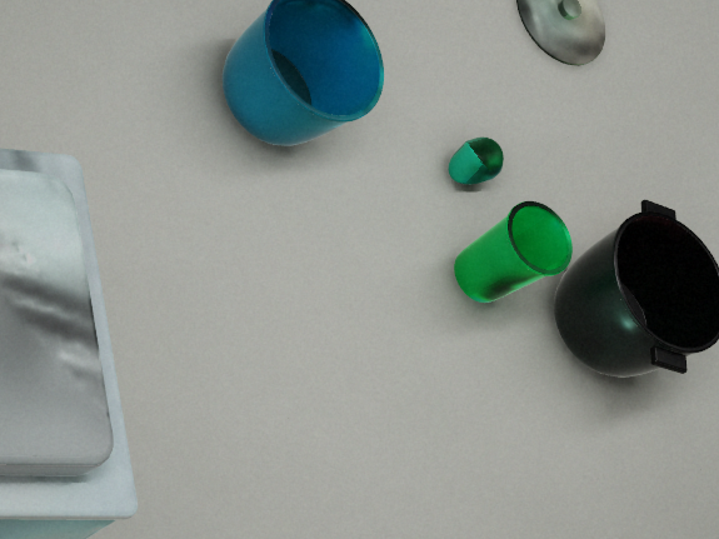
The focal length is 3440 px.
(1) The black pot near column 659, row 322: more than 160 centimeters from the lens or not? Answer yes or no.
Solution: Yes.
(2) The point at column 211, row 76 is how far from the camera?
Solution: Around 254 centimeters.
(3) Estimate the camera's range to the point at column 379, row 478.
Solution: Around 249 centimeters.
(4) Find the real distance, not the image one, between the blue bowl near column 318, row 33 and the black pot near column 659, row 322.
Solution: Around 37 centimeters.
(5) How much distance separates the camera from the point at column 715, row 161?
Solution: Around 284 centimeters.
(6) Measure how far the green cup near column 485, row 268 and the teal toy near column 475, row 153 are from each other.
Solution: Around 10 centimeters.
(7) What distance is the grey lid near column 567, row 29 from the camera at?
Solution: Around 278 centimeters.
